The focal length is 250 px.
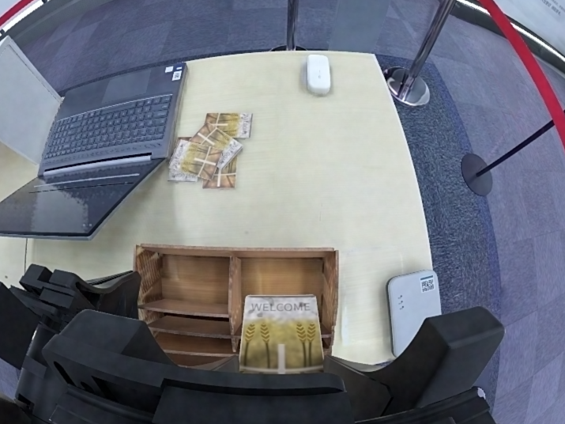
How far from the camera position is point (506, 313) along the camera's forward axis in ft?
3.323

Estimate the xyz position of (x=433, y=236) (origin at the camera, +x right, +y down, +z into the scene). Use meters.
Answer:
(0.765, 0.125, 1.131)

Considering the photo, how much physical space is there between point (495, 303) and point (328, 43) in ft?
6.457

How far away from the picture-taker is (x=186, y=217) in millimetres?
374

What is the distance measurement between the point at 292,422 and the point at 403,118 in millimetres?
1577

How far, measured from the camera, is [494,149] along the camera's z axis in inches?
50.92

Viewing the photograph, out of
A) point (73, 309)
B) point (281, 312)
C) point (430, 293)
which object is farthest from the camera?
point (430, 293)

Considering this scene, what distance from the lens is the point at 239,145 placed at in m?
0.399

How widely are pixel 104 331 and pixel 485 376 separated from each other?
5.754ft

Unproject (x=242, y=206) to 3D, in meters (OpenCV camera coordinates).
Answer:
(-0.059, -0.008, 0.380)

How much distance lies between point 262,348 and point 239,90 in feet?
1.429

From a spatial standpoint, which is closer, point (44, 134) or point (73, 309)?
point (73, 309)

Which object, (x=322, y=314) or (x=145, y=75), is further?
(x=145, y=75)

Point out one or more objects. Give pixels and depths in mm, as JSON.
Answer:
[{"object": "yellow card", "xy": [203, 157], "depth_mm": 392}, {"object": "dark gray laptop", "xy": [107, 132], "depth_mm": 398}, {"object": "white mouse", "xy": [320, 70], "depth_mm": 419}]

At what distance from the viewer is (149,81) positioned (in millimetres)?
430

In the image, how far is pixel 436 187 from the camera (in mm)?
1200

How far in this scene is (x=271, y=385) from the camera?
0.032 metres

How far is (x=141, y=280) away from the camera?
0.724ft
